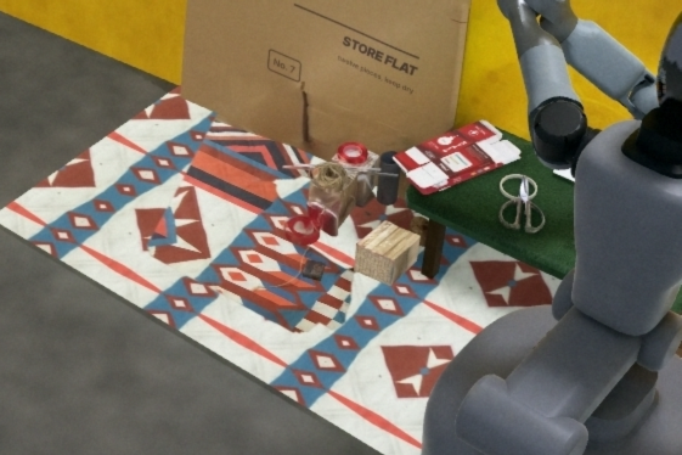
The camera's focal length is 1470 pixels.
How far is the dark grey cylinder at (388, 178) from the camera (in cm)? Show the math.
Actual size ≈ 14.6 cm
Edges: (386, 205), (391, 151)
Size in the image = sqrt((391 - 386)^2 + (205 - 151)^2) = 54 px
Depth = focal length * actual size / size in the image = 1470 * 14.6 / 54 = 397.4 cm
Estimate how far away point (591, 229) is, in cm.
269.7
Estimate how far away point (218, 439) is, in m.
3.250
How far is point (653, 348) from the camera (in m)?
2.837
